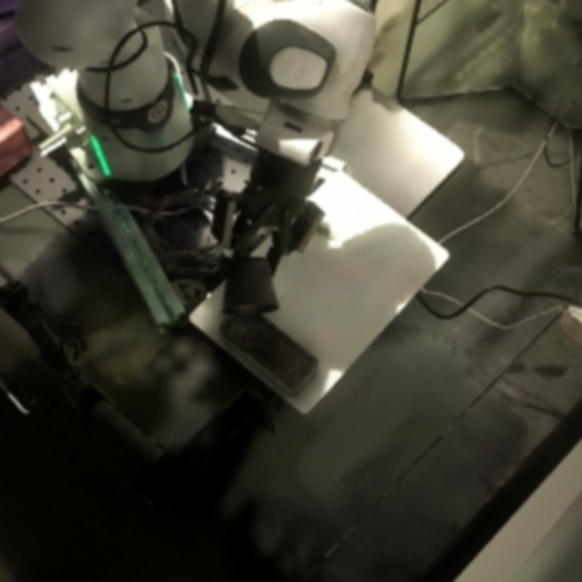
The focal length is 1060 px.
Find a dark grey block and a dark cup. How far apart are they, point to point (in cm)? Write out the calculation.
Dark grey block: pixel (275, 366), depth ~ 130.9 cm
Dark cup: pixel (254, 275), depth ~ 125.5 cm
Gap in the image plane ~ 11.4 cm
Depth gap = 130.9 - 125.5 = 5.4 cm
Distance = sqrt(gap in the image plane**2 + depth gap**2) = sqrt(11.4**2 + 5.4**2) = 12.6 cm
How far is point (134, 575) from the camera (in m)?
1.983
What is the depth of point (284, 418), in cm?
214.2
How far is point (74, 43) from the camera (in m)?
1.111
